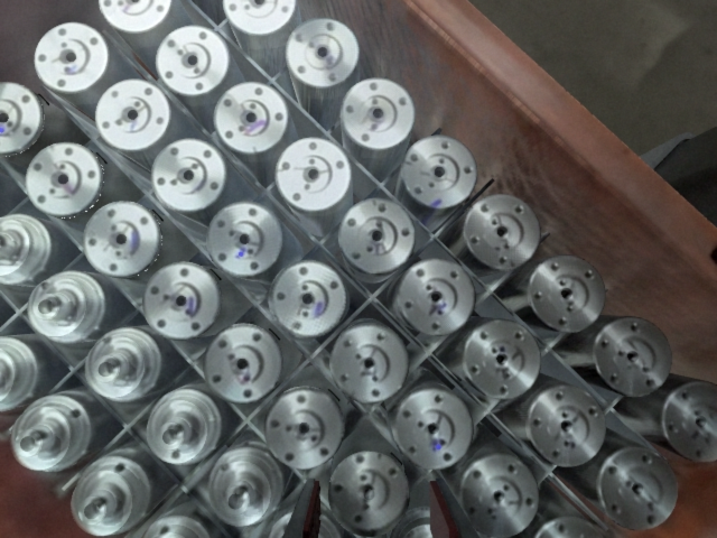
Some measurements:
Input: Find the depth of the metal cylinder located at x=385, y=242. (in cm) Leave out the unit.
Output: 21.3
Input: Given the spot at pixel x=418, y=259 and the spot at pixel x=477, y=243, return the one farther from the camera.
Output: spot at pixel x=418, y=259
Input: Answer this for the image: the spot at pixel x=495, y=187 closer to the camera than the spot at pixel x=365, y=359?
Output: no
Input: What's the camera depth reading for the spot at pixel x=325, y=24? (in cm) Leave out the unit.
Output: 22.3
Input: For the log: distance between the metal cylinder located at x=385, y=242 and the spot at pixel x=136, y=47? (in cm) Leave out the unit.
Output: 17.6
Input: How far does the spot at pixel x=509, y=314 lie from the point of view of this shot? (in cm) Leave out the unit.
Output: 23.7
Input: What's the spatial distance between the spot at pixel x=365, y=359 and the spot at pixel x=418, y=259? (in cm) Leave out the unit.
Output: 11.9
